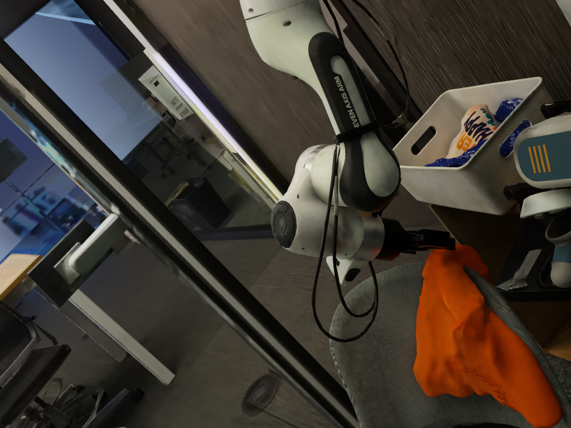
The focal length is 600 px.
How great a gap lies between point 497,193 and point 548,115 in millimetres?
230

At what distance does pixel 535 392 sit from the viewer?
3.296ft

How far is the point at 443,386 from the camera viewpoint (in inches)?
46.19

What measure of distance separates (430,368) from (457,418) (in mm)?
177

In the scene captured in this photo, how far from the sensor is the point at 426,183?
1498mm

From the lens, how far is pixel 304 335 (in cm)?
283.7

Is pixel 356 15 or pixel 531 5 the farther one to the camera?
pixel 356 15

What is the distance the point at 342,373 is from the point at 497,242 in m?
0.706

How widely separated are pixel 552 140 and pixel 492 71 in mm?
1058

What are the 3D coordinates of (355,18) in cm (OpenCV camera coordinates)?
(22.0, -61.4, 189.3)

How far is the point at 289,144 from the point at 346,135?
2200 millimetres

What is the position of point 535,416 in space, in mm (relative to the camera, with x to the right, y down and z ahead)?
(420, 341, 1013)

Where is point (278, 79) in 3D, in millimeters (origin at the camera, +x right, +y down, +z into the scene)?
(-31, -593, 2664)

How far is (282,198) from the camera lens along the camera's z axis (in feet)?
3.015

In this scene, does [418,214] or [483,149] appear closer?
[483,149]

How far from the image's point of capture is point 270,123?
2983mm

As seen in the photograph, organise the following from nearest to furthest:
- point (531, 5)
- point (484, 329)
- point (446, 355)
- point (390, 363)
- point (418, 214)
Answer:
point (484, 329) → point (446, 355) → point (390, 363) → point (531, 5) → point (418, 214)

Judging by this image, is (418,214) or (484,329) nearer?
(484,329)

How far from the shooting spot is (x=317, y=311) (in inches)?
114.81

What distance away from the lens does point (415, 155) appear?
166.3cm

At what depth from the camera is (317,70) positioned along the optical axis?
82.5 cm

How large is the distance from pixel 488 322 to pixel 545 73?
861 millimetres

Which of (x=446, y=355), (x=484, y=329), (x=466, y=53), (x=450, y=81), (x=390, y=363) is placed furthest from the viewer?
(x=450, y=81)
